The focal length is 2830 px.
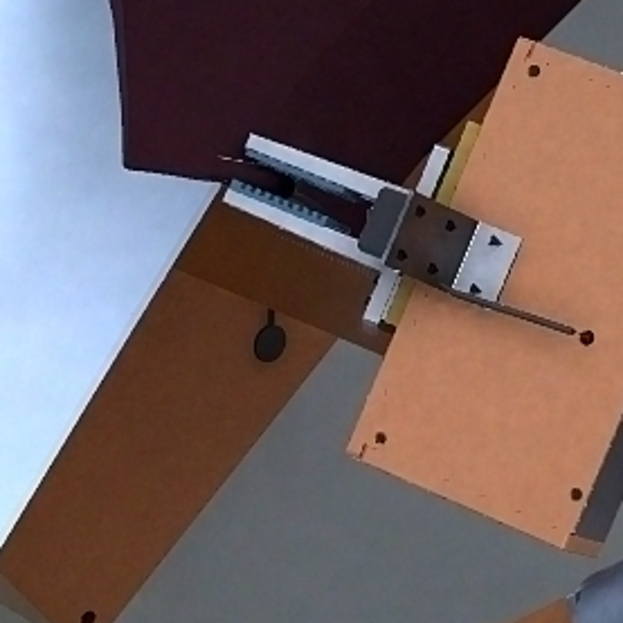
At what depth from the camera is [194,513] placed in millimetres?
2024

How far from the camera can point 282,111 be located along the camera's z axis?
1.063 meters

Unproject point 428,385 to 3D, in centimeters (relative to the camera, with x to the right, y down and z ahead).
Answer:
(4.0, 2.6, 97.6)

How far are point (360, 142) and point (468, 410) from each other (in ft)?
0.550

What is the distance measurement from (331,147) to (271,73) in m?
0.040

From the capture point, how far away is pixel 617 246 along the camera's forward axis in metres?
0.959

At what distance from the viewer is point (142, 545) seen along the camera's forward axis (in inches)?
78.75

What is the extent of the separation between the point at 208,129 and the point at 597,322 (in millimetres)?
173

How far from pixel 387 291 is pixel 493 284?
40mm

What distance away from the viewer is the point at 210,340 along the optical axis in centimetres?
198.9

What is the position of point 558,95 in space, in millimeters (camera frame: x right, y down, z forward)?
(85, -74, 974)

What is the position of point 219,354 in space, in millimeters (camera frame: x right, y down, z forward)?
(-65, 30, 1998)

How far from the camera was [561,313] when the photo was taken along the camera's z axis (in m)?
0.963

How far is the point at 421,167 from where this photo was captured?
5.227 ft

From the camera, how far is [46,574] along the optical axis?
1.949 m

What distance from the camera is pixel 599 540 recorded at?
3.223 feet
